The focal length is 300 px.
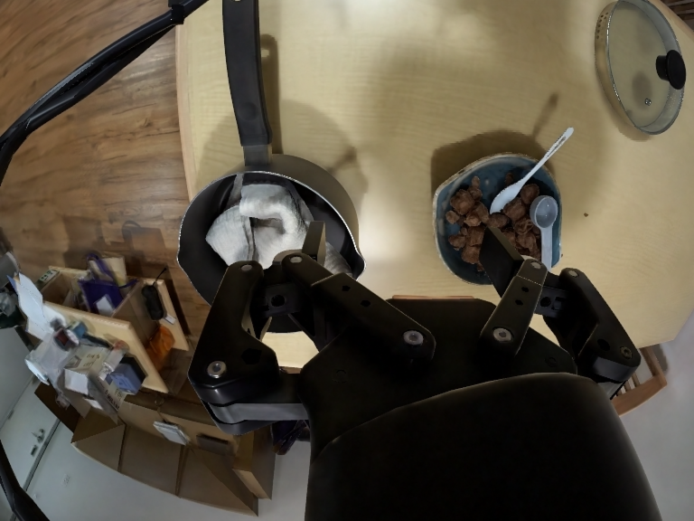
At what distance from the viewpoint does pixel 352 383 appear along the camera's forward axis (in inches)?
2.67

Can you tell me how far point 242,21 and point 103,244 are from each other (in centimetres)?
172.3

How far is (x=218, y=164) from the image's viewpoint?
34.0 centimetres

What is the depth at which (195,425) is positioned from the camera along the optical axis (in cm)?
148.7

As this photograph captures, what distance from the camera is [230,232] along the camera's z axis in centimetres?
34.4

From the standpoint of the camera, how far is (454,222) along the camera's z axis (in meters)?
0.360

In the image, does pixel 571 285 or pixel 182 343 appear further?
pixel 182 343

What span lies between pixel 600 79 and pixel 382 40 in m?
0.299

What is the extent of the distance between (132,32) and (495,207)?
38.6 centimetres

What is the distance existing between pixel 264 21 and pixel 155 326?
1.644 m

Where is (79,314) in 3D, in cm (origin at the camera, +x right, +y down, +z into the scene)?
(-125.3, 25.2, 100.1)

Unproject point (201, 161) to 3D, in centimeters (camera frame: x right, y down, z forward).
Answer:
(-18.6, -12.6, 33.8)

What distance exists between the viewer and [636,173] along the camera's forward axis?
12.06 inches

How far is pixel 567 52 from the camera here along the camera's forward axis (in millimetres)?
238

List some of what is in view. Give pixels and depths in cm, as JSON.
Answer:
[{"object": "grey measuring spoon", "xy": [544, 211], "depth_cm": 32.6}, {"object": "glass lid", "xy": [634, 80], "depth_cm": 20.4}, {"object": "white plastic spoon", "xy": [498, 200], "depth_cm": 33.9}]

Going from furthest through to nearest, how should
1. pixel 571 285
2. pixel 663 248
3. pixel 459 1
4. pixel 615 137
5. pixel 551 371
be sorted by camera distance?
1. pixel 663 248
2. pixel 615 137
3. pixel 459 1
4. pixel 571 285
5. pixel 551 371

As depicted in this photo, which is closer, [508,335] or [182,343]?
[508,335]

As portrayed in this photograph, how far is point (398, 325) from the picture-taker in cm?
7.7
